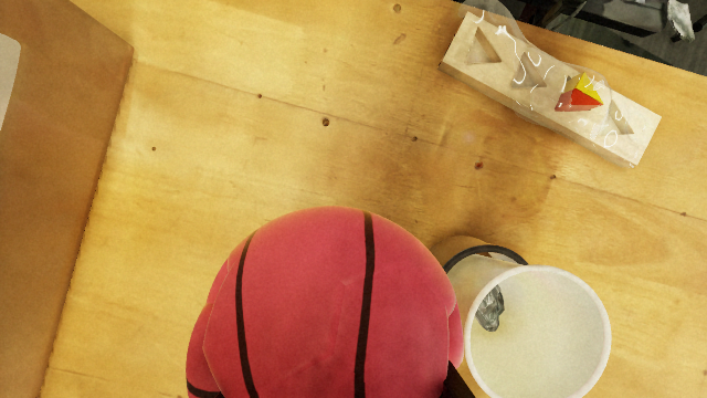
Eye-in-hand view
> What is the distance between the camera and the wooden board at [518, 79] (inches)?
9.7 in
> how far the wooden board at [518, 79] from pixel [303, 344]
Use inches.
11.3 in
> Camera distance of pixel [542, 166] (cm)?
26.5 cm
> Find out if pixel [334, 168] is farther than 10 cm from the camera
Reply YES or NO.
YES
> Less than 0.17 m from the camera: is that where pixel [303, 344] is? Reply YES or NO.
YES
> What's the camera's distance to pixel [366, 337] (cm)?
7.4 cm
